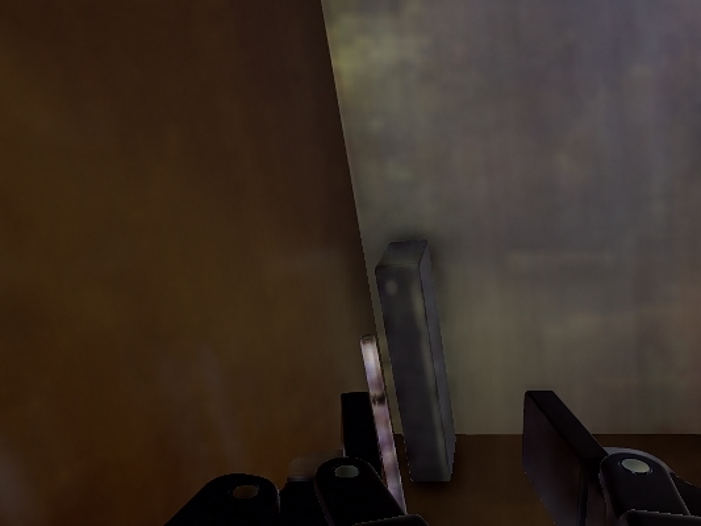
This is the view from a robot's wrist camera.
[request] So how far away from us is the grey box located at x=430, y=382 in this picture, in m? Roughly is fine. Tell me briefly.
[reply] Depth: 0.33 meters.
[request] Of the thin rod located at x=379, y=404 and point x=685, y=161, which is a longer way from the camera? Tell me briefly.
[reply] It's point x=685, y=161.
[request] Looking at this photo, is point x=606, y=109 farther from the camera than point x=147, y=363? Write 1 for yes and 0 for no.
[reply] 1
[request] Point x=468, y=205 — depth, in m? Roughly is fine. Tell me briefly.
[reply] About 0.34 meters from the camera.
[request] distance from camera to point x=652, y=376, in m? Roughly is fine. Tell me briefly.
[reply] That's 0.35 meters.
[request] What distance is point x=372, y=80 from the camera at, in m? Roughly is fine. Tell me briefly.
[reply] Maybe 0.33 meters.
[request] Give the depth of point x=333, y=304 relative to the camera. In m, please. Roughly is fine. Tell me briefly.
[reply] It's 0.30 meters away.
